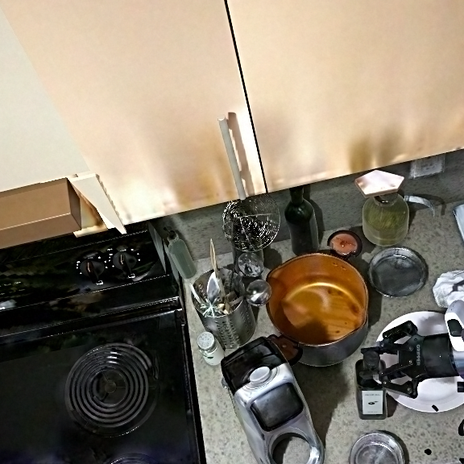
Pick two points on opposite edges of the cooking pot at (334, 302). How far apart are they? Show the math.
True size ≈ 25.3 cm
Edge pixels: (314, 253), (320, 366)
Size in pixels = √((320 - 314)² + (366 - 253)²) = 113 px
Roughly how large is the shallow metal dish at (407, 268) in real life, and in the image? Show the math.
True size ≈ 13.3 cm
Edge pixels: (367, 272), (425, 272)
Size in pixels = 425 - 367 = 58 px
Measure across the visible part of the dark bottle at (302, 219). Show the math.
True size ≈ 6.7 cm
Edge pixels: (286, 223), (315, 217)
Size in pixels = √((315 - 286)² + (223 - 217)²) = 30 px
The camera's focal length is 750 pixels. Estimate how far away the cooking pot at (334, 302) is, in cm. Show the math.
Depth = focal length × true size / size in pixels = 750 × 25.3 / 113 = 167.9 cm
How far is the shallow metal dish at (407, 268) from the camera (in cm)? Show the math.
Depth = focal length × true size / size in pixels = 750 × 13.3 / 58 = 172.0 cm
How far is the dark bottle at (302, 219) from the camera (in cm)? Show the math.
Depth = focal length × true size / size in pixels = 750 × 6.7 / 30 = 167.5 cm
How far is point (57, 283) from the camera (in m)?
1.650
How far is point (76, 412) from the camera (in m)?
1.708
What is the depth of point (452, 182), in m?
1.774
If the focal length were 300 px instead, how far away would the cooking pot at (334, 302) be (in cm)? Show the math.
Depth = focal length × true size / size in pixels = 300 × 25.3 / 113 = 67.2 cm
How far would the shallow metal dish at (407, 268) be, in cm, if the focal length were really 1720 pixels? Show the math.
Depth = focal length × true size / size in pixels = 1720 × 13.3 / 58 = 394.4 cm
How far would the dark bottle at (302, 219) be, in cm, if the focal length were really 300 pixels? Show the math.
Depth = focal length × true size / size in pixels = 300 × 6.7 / 30 = 67.0 cm
